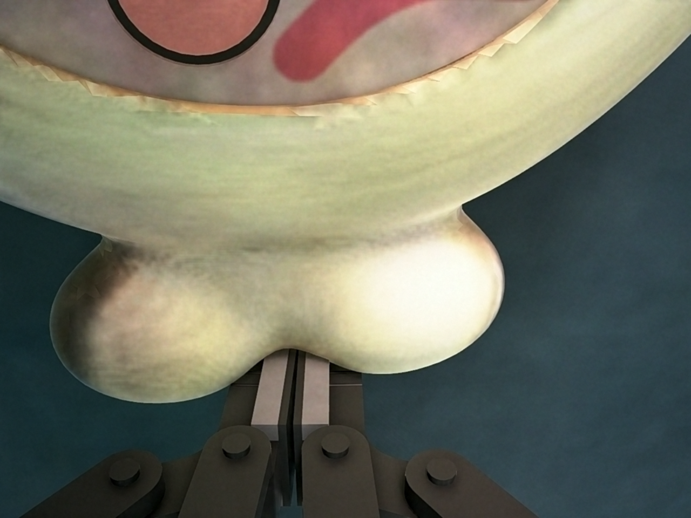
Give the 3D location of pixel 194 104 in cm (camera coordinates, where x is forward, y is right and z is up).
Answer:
(9.4, -2.2, 2.2)

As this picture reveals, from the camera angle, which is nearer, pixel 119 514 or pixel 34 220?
pixel 119 514

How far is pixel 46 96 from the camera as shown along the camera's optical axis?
90 mm

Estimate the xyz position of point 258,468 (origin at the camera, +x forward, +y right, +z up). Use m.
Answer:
(0.113, -0.015, -0.036)

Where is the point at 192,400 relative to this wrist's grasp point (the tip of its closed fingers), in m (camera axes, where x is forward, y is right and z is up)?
(0.060, -0.039, -0.020)

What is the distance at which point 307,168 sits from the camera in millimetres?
103

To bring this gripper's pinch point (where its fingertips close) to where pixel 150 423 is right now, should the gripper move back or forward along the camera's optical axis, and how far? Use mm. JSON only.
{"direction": "forward", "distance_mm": 62}

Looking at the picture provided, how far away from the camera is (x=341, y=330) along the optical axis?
0.13m

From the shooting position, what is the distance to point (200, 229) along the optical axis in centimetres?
11.1

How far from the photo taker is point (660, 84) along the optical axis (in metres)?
0.19

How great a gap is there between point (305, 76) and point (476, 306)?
0.201 feet

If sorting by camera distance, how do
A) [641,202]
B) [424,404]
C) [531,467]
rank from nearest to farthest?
[641,202] → [424,404] → [531,467]

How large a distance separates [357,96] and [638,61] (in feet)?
0.16

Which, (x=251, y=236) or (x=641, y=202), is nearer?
(x=251, y=236)

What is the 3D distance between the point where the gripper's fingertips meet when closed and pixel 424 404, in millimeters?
90

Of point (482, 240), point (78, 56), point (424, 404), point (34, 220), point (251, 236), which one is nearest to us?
point (78, 56)

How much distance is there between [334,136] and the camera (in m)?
0.10

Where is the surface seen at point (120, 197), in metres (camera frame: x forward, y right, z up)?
(0.104, -0.035, 0.010)

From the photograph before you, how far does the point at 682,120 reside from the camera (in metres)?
0.19

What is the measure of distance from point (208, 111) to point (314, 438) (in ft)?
0.20

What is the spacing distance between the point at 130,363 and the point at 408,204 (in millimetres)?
60

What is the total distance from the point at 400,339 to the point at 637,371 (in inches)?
5.84

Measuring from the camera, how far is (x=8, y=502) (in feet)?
0.73

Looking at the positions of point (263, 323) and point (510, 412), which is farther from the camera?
point (510, 412)

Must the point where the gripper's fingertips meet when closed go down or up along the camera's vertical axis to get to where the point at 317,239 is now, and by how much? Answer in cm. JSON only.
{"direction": "up", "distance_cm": 3.0}

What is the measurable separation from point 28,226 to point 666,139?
0.596 feet

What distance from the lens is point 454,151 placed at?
107mm
